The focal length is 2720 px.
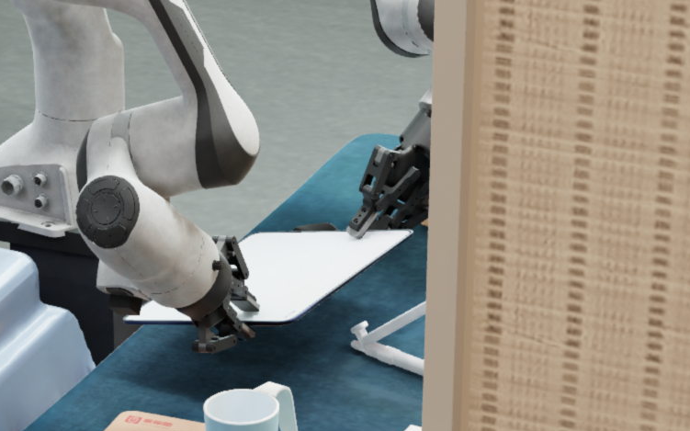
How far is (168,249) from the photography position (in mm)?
2698

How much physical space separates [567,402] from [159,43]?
2.404 feet

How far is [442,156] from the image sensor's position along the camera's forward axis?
2.059m

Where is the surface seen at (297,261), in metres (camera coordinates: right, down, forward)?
(-0.055, 0.053, 3.117)

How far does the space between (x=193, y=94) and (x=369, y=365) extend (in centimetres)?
51.1

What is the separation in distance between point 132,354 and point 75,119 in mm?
368

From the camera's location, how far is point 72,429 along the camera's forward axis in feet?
9.590

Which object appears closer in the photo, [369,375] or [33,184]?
[369,375]

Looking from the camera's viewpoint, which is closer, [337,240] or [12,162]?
[337,240]

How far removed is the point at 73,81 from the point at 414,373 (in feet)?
1.916

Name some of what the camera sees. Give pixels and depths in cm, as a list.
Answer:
- light blue cup (233,413): 278.9 cm
- white foldable stand (382,353): 307.3 cm

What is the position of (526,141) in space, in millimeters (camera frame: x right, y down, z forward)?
(137, -56, 2051)

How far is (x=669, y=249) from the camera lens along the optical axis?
2.043 meters

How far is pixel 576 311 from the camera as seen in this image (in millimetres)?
2092

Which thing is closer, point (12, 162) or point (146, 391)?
point (146, 391)

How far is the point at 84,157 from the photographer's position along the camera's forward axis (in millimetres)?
2737

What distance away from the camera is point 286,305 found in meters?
2.967

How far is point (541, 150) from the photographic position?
2.050 m
